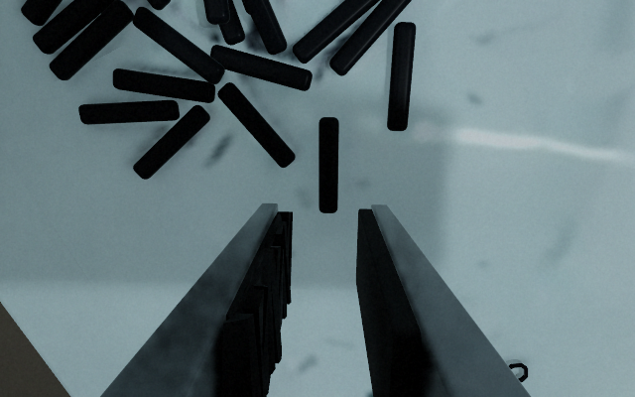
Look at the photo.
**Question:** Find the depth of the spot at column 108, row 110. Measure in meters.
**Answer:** Maybe 0.094 m.

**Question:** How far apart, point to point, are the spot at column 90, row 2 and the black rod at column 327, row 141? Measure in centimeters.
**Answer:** Estimated: 6.6 cm.

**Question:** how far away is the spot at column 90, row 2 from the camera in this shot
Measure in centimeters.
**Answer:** 8.8 cm.

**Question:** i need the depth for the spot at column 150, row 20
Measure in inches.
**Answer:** Approximately 3.4 in.

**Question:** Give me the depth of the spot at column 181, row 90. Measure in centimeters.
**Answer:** Roughly 9.3 cm.

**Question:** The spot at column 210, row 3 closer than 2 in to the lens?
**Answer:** No.

